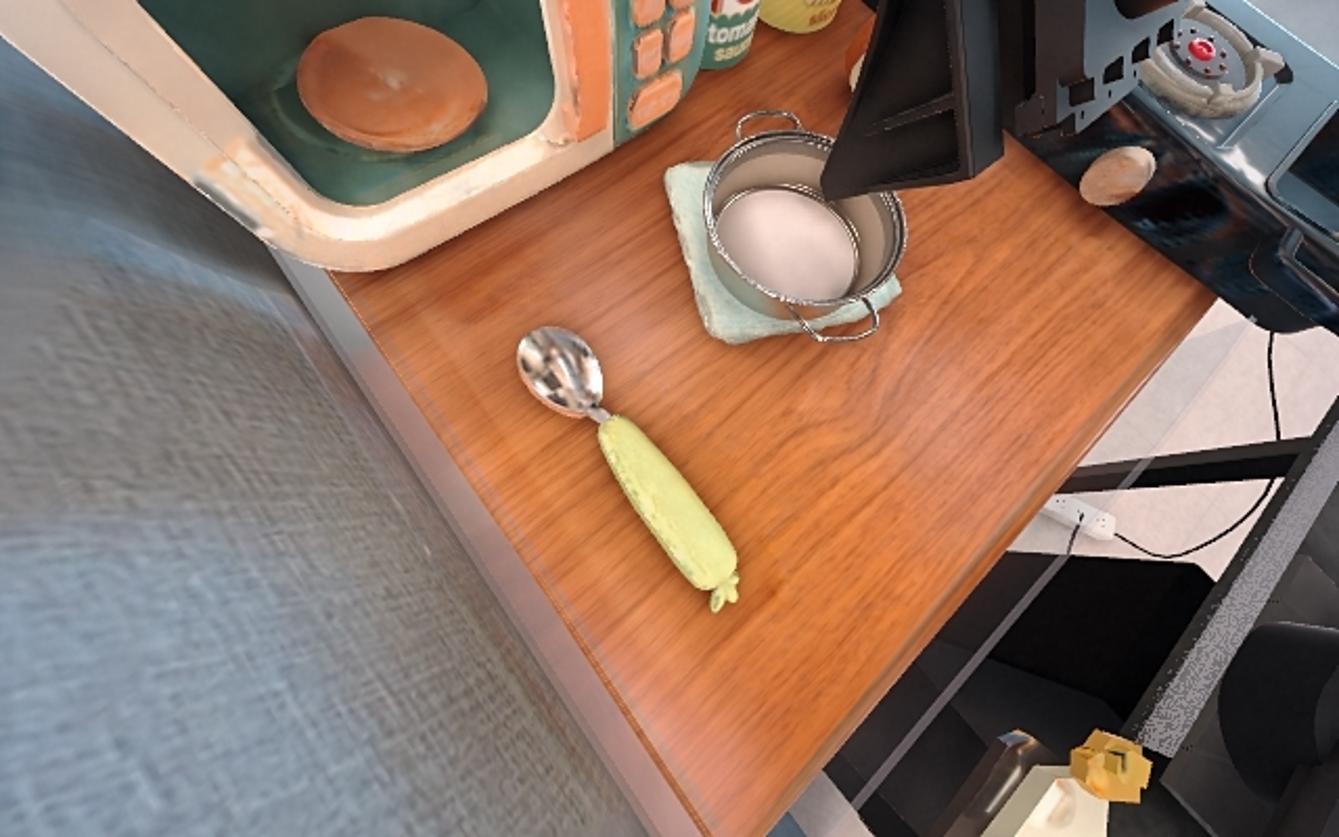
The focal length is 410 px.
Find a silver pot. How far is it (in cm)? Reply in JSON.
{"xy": [783, 260], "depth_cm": 22.1}
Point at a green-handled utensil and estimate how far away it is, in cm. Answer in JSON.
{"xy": [710, 566], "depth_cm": 17.3}
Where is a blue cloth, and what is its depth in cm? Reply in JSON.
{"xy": [718, 317], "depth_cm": 21.2}
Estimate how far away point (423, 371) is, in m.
0.196
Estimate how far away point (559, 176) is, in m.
0.223
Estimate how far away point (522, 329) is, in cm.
20.6
